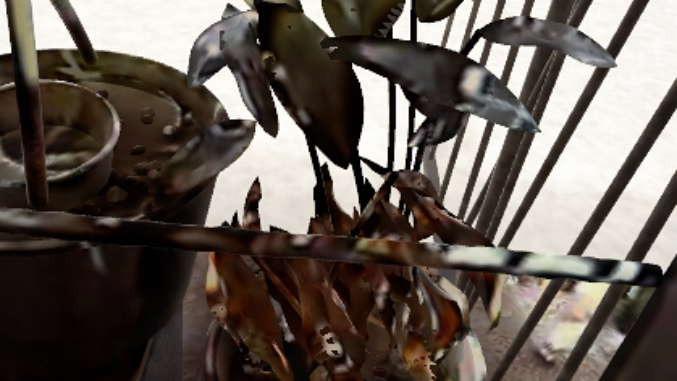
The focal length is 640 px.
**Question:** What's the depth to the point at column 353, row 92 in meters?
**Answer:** 0.28 m

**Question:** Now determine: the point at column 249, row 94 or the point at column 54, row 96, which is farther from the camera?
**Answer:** the point at column 54, row 96

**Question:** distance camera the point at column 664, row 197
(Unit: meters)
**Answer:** 0.33 m

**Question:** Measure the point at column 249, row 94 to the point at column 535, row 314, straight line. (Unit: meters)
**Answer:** 0.29 m

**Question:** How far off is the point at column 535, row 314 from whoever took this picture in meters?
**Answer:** 0.48 m

